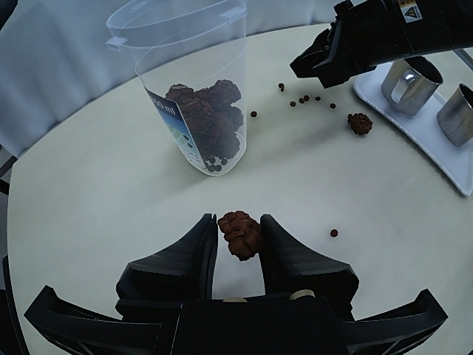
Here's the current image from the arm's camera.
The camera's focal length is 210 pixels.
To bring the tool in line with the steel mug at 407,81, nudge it right.
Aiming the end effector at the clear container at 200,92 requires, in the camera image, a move up.
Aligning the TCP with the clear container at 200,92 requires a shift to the left.
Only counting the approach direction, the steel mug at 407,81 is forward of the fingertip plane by 0.104 m.
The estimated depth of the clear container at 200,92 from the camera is 0.111 m.
